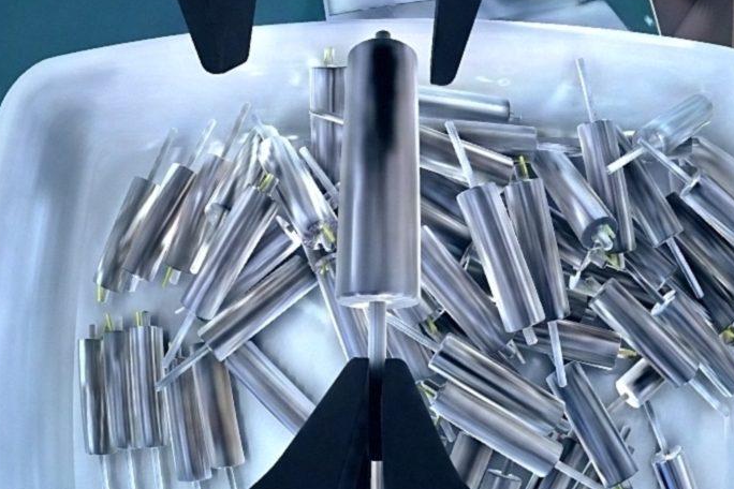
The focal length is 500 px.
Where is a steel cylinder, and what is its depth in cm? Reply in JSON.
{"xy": [363, 255], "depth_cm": 7.9}
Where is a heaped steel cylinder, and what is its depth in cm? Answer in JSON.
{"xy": [532, 450], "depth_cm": 16.2}
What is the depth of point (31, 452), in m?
0.160
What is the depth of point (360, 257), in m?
0.079
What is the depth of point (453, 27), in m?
0.067
